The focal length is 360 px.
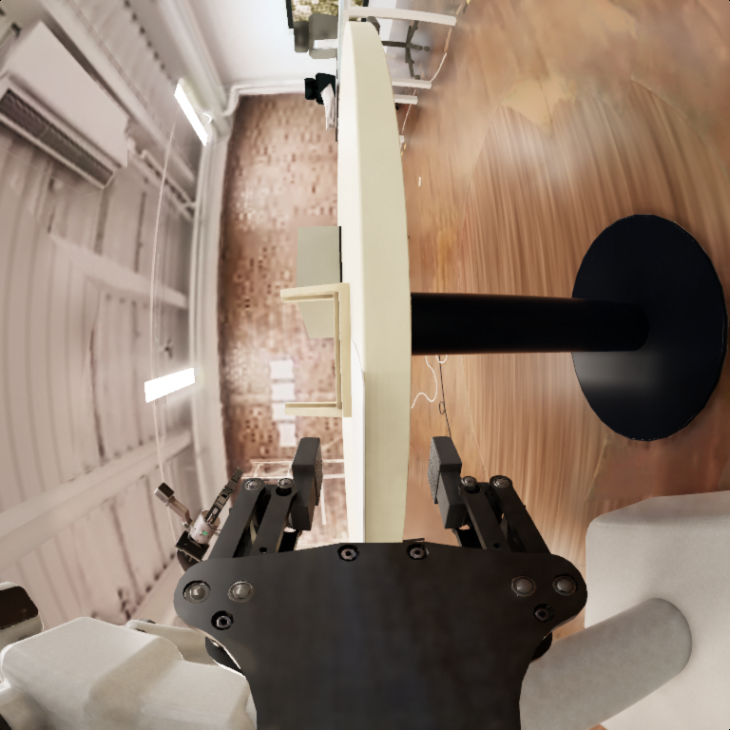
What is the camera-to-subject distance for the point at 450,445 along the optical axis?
0.120m

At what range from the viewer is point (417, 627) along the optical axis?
5.4cm

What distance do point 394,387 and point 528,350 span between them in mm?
601

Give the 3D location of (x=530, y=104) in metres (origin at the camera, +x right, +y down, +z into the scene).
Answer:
(0.656, -1.031, 1.030)

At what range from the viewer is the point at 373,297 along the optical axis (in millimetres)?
164

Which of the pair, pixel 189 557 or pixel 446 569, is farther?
pixel 189 557

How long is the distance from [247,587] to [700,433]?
89.1 centimetres

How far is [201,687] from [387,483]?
0.423 meters

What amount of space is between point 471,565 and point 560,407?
1239 mm

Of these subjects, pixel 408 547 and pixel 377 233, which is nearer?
pixel 408 547

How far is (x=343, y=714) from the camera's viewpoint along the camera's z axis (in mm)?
38

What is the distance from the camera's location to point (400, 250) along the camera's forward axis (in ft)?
0.537

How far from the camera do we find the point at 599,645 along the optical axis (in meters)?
0.303

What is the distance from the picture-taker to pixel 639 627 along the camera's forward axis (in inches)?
12.00

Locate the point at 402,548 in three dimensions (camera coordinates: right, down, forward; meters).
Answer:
(0.009, 0.042, 0.074)

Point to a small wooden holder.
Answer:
[341,378]

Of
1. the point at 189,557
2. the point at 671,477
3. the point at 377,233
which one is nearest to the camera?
the point at 377,233

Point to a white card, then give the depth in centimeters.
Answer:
(354, 359), 21.1 centimeters

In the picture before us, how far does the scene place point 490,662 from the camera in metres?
0.045
